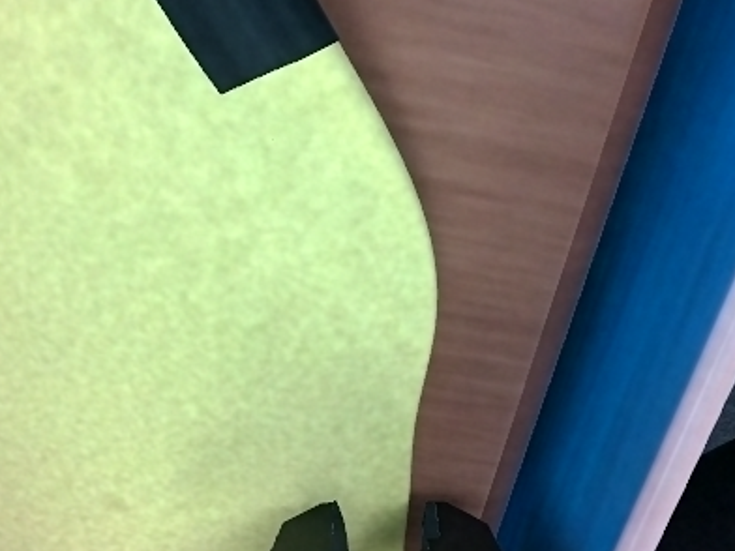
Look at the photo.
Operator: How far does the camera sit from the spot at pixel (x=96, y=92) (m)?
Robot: It's roughly 0.085 m from the lens.
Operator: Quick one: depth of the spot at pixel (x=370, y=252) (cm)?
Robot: That's 9.7 cm.
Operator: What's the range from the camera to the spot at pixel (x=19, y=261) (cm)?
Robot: 9.7 cm, roughly.
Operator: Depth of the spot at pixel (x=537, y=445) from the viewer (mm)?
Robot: The depth is 128 mm.
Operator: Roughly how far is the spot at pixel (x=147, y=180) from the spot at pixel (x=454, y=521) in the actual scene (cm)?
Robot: Estimated: 7.4 cm.
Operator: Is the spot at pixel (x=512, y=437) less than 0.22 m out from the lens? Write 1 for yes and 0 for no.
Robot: 1
